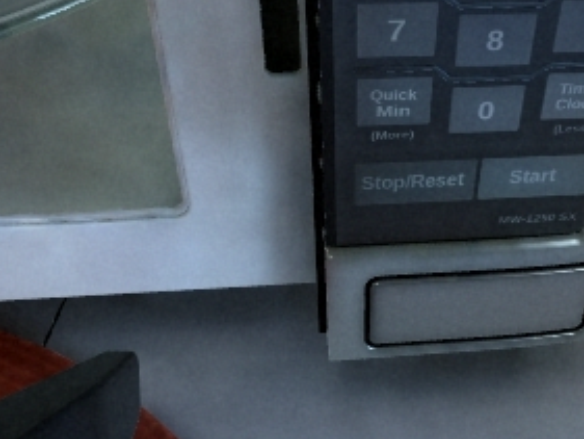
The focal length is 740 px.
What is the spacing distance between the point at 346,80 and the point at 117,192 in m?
0.101

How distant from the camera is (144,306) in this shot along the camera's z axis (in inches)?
10.67

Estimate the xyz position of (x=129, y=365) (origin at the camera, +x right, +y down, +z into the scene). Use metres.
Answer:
(-0.021, 0.019, 0.105)

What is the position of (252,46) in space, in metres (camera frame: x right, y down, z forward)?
(-0.009, -0.042, 0.181)

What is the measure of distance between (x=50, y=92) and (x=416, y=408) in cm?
16.8

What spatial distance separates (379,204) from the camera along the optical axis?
0.177m

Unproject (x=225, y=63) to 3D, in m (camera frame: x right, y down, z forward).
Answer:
(-0.016, -0.039, 0.185)

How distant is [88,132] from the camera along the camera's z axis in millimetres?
255

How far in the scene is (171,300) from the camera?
0.273 metres

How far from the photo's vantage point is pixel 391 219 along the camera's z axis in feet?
0.592

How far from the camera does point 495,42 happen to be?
14.8 centimetres

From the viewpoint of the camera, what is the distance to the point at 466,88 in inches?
6.13

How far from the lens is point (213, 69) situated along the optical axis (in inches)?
7.31

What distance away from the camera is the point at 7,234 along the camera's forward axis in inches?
8.70
